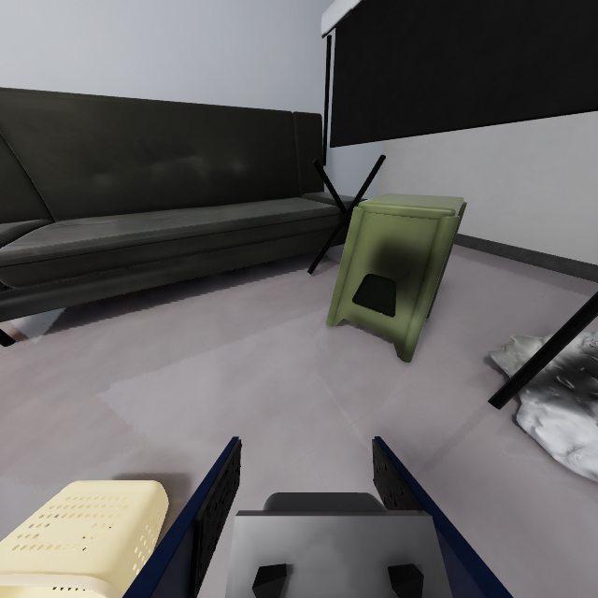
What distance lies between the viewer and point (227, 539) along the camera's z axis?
1.127 ft

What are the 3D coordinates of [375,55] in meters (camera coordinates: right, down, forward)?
(0.211, -0.675, 0.533)

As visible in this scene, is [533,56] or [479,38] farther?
[479,38]

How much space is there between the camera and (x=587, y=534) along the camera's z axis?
1.105 feet

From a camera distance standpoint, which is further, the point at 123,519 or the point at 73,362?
the point at 73,362

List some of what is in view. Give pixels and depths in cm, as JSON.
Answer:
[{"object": "green stool", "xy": [377, 294], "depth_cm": 61.7}]

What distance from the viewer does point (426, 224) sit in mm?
461

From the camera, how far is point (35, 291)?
26.52 inches

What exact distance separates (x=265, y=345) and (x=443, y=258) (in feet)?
1.960

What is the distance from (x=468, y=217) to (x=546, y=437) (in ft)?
4.963

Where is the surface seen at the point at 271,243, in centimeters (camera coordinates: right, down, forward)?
(-14.1, -28.5, 98.5)

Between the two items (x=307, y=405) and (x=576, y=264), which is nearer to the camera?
(x=307, y=405)

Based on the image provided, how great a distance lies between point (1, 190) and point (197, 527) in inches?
62.01

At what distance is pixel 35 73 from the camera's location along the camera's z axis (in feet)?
2.796

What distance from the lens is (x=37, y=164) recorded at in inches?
33.64

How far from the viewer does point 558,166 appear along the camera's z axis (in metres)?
1.014

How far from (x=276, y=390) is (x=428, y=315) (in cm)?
67.4

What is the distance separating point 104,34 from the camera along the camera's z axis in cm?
88.1
